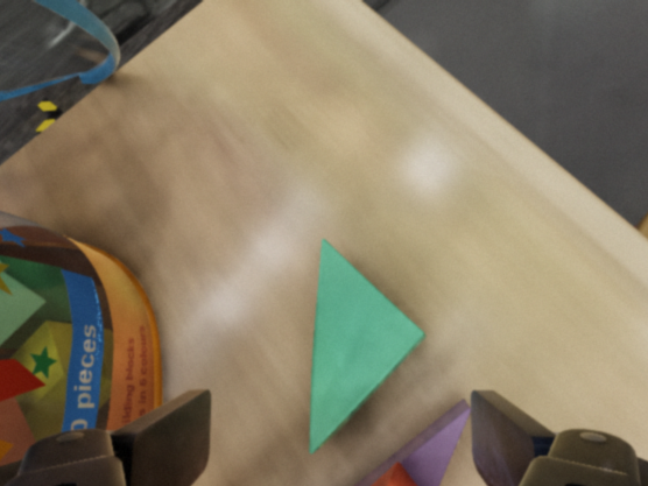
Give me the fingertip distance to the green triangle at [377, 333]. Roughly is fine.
approximately 7 centimeters
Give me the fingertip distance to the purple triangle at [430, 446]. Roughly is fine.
approximately 7 centimeters
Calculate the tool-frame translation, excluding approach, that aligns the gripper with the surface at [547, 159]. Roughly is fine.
right by 12 centimeters / up by 12 centimeters
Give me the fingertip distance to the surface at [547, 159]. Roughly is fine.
approximately 19 centimeters
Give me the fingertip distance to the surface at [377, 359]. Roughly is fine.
approximately 6 centimeters
